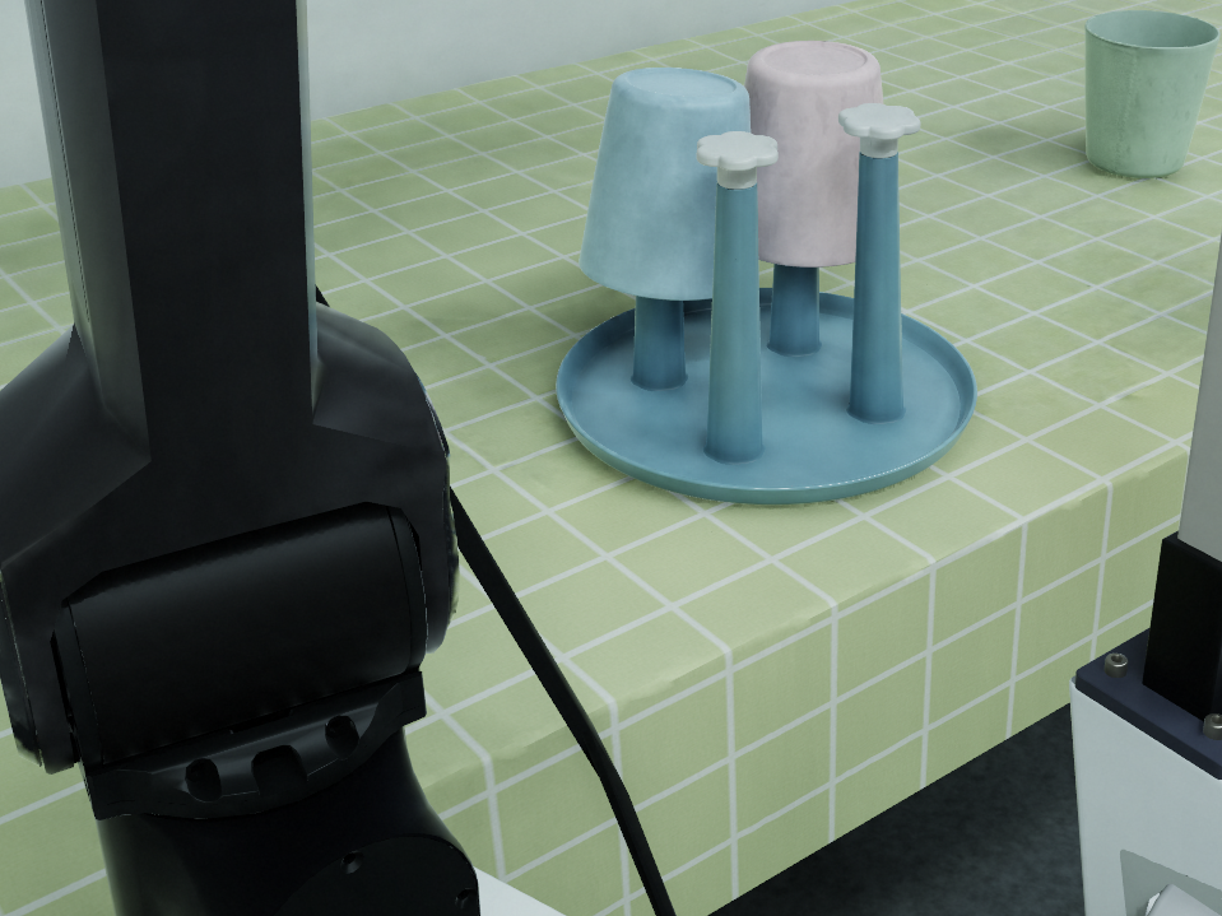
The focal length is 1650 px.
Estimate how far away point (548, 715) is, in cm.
54.2
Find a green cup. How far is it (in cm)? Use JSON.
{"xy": [1169, 79], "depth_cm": 92.4}
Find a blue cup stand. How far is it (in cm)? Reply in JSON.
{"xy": [854, 414], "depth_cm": 71.1}
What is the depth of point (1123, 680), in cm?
53.6
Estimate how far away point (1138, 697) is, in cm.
52.8
